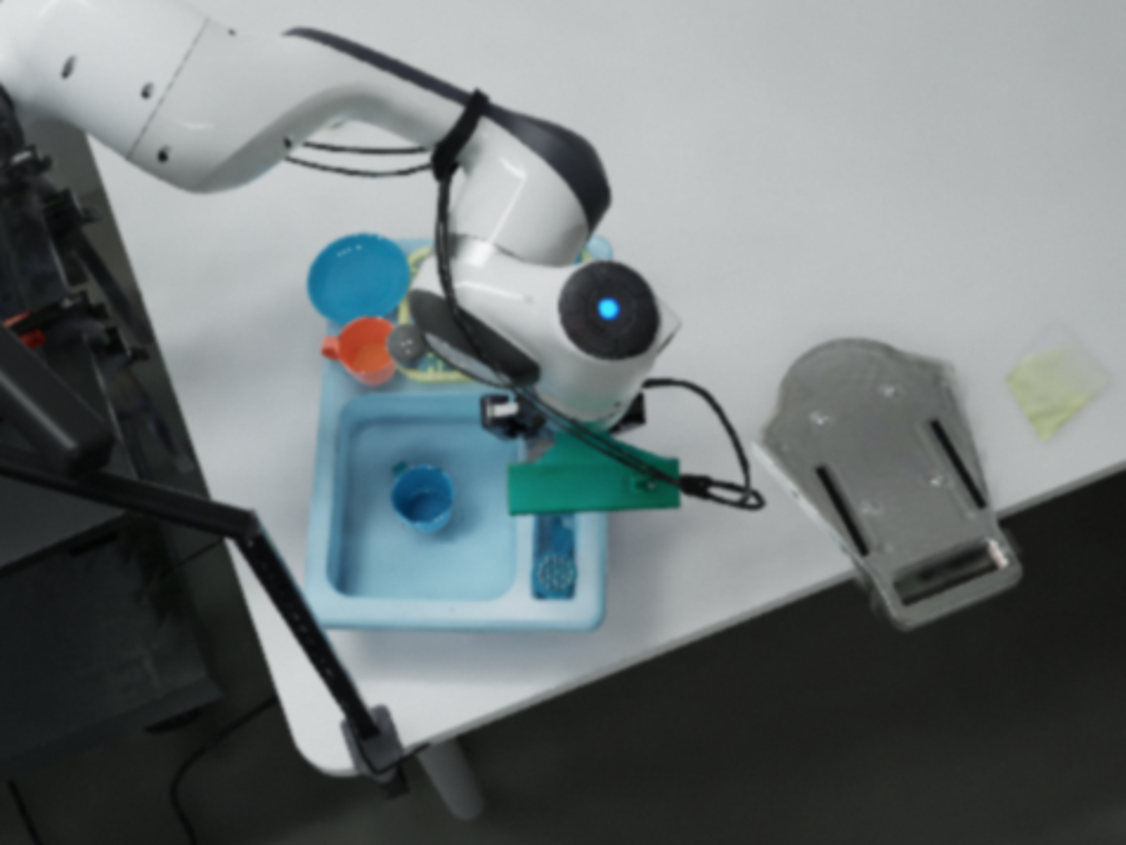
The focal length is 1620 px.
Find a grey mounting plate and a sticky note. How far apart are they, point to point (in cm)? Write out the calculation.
Grey mounting plate: pixel (909, 446), depth ≈ 148.7 cm
Sticky note: pixel (1037, 379), depth ≈ 150.9 cm
Gap across the image ≈ 14.1 cm
Depth gap = 150.9 - 148.7 = 2.2 cm
Straight-line distance = sqrt(gap across the image^2 + depth gap^2) = sqrt(14.1^2 + 2.2^2) = 14.3 cm
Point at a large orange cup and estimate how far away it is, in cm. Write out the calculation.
Location: (353, 349)
Edge pixels: (348, 371), (384, 319)
Size in the image = sqrt((384 - 348)^2 + (371 - 319)^2) = 63 px
Actual size ≈ 5.9 cm
Depth = focal length * actual size / size in the image = 1620 * 5.9 / 63 = 151.7 cm
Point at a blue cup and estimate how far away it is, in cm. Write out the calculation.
Location: (419, 500)
Edge pixels: (390, 495), (454, 495)
Size in the image = 454 - 390 = 64 px
Actual size ≈ 6.1 cm
Depth = focal length * actual size / size in the image = 1620 * 6.1 / 64 = 154.4 cm
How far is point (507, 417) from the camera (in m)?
1.325
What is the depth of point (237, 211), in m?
1.723
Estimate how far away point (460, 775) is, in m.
1.906
